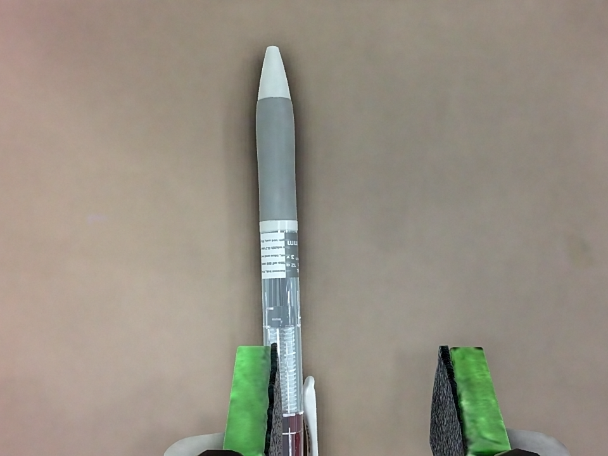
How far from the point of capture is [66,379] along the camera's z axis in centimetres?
23.1

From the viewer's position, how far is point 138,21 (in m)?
0.239

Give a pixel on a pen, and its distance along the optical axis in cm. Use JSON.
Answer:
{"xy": [285, 261], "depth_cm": 22.2}

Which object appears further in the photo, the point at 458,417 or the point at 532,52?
the point at 532,52

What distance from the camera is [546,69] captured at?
0.235 m

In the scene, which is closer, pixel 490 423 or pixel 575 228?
pixel 490 423

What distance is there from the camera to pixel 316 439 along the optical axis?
22.3cm

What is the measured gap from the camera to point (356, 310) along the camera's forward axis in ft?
0.757

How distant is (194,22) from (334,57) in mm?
43

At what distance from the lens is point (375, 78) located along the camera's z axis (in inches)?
9.28

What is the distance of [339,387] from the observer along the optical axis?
229mm

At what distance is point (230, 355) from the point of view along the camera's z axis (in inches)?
9.08

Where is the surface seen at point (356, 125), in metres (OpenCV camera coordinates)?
(0.015, -0.030, 0.235)

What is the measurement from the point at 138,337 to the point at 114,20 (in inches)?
3.68

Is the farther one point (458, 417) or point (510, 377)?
point (510, 377)

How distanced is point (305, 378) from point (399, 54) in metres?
0.099

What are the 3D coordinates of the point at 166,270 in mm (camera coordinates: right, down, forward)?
(-40, 12, 233)

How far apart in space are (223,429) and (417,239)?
0.255 ft
